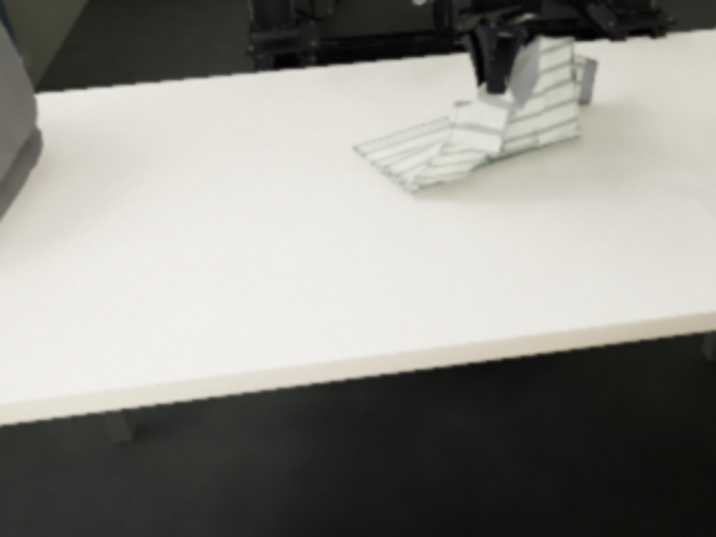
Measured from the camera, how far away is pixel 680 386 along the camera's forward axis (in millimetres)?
1656

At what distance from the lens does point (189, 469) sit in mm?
1599

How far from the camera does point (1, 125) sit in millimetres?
937

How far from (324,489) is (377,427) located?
0.179 meters

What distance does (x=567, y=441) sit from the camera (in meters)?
1.568

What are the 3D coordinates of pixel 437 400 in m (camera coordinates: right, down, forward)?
(0.174, 0.283, 1.686)

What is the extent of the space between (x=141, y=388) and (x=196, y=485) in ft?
2.965

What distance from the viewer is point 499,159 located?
987mm

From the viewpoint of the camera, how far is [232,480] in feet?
5.142

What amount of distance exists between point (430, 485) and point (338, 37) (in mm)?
861

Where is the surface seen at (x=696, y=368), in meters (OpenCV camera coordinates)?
(0.751, 0.220, 1.693)

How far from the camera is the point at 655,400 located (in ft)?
5.353

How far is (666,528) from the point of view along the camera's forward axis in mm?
1395

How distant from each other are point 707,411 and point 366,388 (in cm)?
72.2

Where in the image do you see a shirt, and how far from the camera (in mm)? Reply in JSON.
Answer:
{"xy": [547, 102], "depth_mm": 993}
